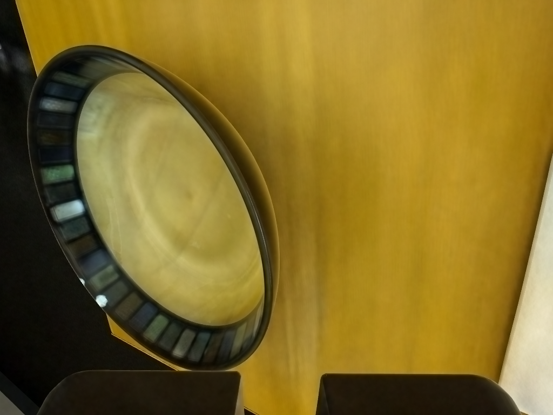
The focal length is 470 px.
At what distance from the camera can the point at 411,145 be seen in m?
0.216

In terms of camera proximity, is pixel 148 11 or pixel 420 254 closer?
pixel 420 254

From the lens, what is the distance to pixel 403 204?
0.230 meters

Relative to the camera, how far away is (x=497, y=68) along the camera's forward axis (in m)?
0.182

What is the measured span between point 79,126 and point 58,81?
0.043 meters

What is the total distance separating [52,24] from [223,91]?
0.550 feet

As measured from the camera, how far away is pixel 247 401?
38.8 cm

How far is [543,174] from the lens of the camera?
0.187 metres

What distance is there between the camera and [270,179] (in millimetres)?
276

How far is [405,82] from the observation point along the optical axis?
0.675 ft

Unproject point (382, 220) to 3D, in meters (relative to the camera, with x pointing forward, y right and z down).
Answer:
(0.241, 0.055, 0.007)

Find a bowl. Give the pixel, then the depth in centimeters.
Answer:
(121, 174), 33.5 centimeters

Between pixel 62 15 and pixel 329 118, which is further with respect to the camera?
pixel 62 15

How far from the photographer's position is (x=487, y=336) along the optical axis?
0.757 feet

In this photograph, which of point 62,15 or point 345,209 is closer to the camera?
point 345,209

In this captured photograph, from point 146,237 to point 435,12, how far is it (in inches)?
9.76

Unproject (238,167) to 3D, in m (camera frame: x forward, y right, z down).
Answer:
(0.205, -0.017, -0.018)

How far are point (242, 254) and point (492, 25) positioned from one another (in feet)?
0.608
